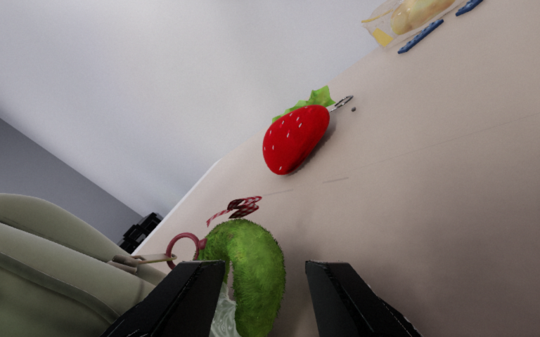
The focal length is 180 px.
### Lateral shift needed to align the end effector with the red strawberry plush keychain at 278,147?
Right: 12 mm.

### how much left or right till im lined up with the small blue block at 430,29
Right: 219 mm.

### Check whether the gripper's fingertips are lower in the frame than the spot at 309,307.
No.

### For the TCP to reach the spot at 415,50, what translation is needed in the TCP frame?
Right: 193 mm; up: 203 mm; forward: 149 mm.

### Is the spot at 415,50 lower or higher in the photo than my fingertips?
Higher.

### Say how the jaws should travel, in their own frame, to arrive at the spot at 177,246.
Left: 161 mm; down: 87 mm; forward: 238 mm.

